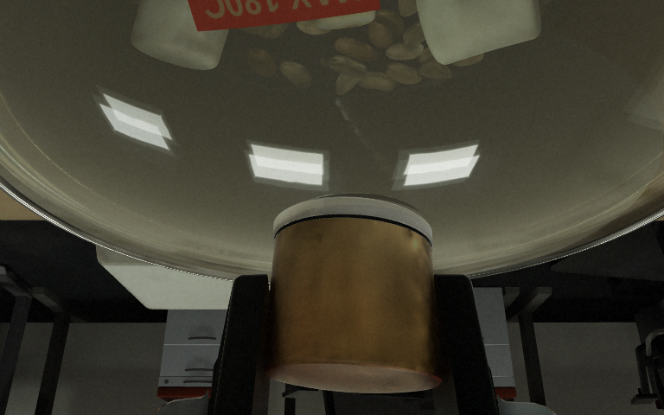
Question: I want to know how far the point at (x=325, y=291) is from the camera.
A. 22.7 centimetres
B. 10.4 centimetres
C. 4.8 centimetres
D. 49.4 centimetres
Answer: B

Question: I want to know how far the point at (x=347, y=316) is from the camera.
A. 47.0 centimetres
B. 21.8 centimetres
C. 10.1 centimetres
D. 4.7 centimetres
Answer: C

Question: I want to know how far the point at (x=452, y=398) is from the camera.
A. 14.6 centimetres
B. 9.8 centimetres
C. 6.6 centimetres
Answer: B

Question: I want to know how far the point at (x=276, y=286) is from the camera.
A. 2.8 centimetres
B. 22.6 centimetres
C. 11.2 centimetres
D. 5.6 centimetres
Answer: C

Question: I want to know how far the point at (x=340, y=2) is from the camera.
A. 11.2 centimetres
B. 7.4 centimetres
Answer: B

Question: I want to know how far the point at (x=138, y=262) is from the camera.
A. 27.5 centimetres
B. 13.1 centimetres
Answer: A

